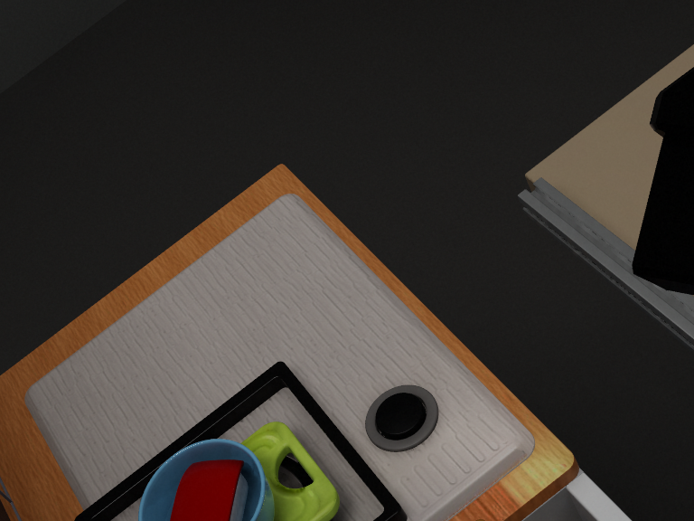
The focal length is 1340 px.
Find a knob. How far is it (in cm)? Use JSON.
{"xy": [395, 412], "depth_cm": 77.3}
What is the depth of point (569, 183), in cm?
86.4
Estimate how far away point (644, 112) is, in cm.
87.4
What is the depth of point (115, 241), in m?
2.167
